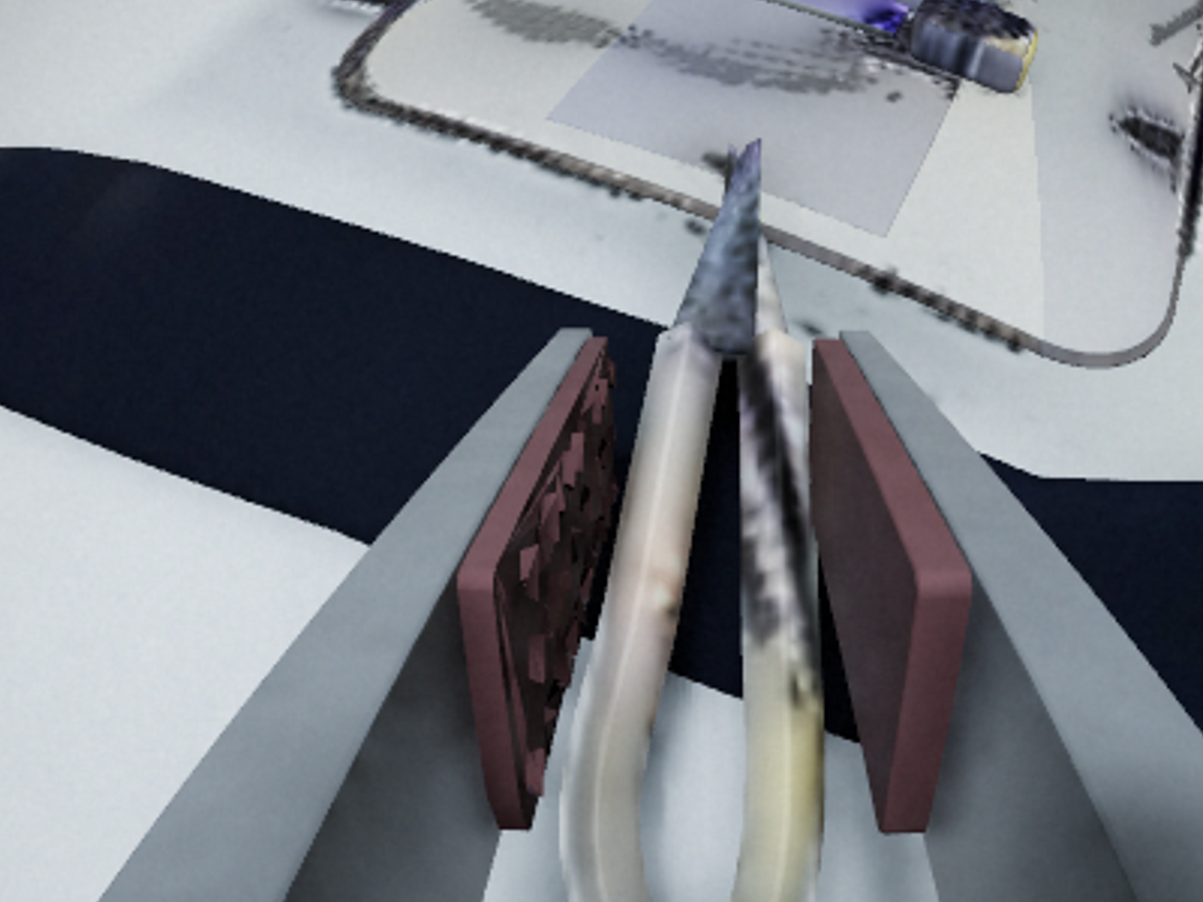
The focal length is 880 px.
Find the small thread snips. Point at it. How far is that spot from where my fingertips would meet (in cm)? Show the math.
Where the fingertips would meet: pixel (714, 419), depth ≈ 9.8 cm
Small thread snips: pixel (777, 596), depth ≈ 8.8 cm
Forward = object depth - fingertip depth = 8.8 - 9.8 = -1.0 cm
Right of the fingertips ≈ 0.6 cm
Down from the fingertips ≈ 1.9 cm
Distance = sqrt(forward^2 + right^2 + down^2) = sqrt((-1.0)^2 + 0.6^2 + 1.9^2) = 2.2 cm
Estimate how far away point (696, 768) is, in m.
0.109
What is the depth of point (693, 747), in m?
0.110
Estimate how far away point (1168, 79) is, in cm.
16.2
